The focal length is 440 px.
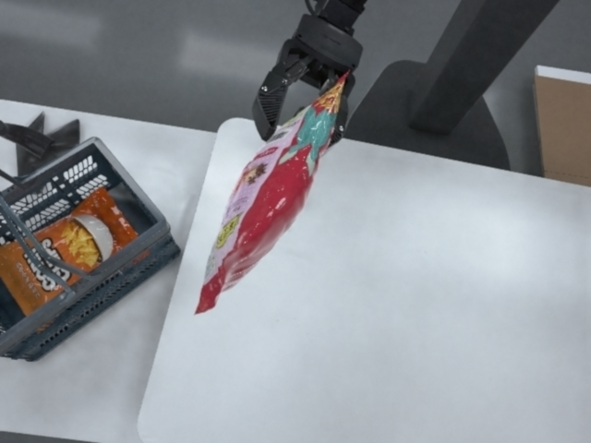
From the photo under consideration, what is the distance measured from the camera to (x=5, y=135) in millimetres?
763

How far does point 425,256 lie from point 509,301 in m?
0.169

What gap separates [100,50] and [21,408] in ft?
5.134

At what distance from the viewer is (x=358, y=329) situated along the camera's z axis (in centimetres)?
74.7

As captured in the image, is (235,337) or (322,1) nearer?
(322,1)

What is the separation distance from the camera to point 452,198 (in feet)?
2.810

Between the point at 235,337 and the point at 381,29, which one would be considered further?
the point at 381,29

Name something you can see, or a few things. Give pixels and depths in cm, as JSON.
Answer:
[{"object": "grey blue plastic crate", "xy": [19, 332], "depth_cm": 60.0}, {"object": "red snack bag", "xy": [239, 235], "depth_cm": 33.4}]

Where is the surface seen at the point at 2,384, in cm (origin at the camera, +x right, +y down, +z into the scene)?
(-47.3, 26.3, 70.5)

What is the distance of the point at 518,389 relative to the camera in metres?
0.735

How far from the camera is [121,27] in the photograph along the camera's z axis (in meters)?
1.878

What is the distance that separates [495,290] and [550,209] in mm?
218

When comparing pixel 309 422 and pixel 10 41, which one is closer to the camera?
pixel 309 422

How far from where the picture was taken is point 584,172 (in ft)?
5.588

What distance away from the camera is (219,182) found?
2.700ft

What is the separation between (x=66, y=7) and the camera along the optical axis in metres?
1.891

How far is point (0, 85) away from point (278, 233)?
1.869 metres

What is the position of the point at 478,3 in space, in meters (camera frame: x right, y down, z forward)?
(0.428, -0.509, 1.018)
